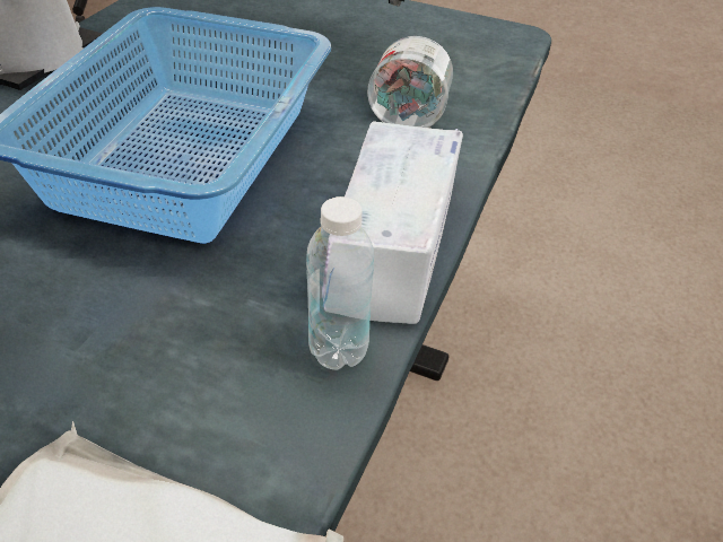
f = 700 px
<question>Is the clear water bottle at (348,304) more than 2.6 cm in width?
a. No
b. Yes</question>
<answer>b</answer>
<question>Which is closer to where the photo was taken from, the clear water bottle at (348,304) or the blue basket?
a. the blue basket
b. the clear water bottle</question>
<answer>b</answer>
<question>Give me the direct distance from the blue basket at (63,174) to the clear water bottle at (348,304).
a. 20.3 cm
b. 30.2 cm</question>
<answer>b</answer>
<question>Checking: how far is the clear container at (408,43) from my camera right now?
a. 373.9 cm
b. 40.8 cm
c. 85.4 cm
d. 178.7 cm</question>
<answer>c</answer>
